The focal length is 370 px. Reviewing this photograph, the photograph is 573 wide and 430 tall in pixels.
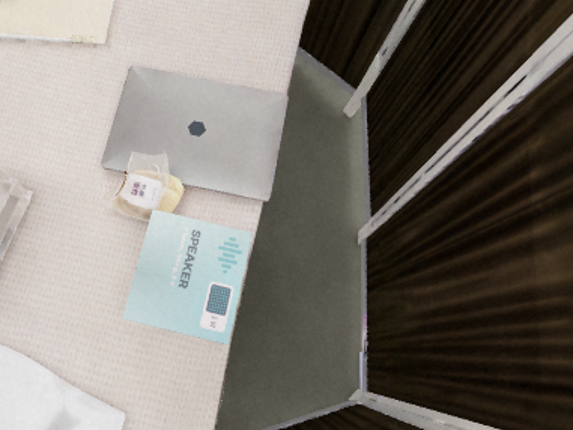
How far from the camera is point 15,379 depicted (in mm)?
458

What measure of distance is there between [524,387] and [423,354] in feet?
1.000

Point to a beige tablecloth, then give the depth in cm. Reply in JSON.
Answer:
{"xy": [188, 12], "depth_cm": 73.5}

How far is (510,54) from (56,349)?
0.839 m

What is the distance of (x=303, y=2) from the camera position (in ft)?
2.648

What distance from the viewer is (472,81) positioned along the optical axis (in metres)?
0.801

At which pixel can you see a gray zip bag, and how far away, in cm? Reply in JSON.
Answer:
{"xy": [14, 402], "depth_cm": 44.7}

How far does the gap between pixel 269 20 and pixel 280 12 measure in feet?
0.094

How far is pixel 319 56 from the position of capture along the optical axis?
5.079ft

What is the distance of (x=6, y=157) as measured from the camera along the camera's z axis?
559 mm

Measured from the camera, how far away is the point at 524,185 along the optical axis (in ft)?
2.079

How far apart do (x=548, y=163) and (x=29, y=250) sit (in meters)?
0.762

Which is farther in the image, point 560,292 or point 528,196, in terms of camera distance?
point 528,196

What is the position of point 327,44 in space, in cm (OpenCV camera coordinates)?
(9.6, -60.8, 148.0)

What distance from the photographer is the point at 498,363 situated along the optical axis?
0.671m

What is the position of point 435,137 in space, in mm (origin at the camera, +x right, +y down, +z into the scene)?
(287, -159, 927)

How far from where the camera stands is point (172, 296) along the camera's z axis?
1.553 feet

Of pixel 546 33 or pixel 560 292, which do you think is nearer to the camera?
pixel 560 292

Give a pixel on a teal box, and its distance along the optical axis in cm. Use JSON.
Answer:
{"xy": [188, 275], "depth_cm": 48.8}

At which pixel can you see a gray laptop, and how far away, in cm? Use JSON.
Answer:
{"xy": [214, 151], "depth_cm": 64.0}
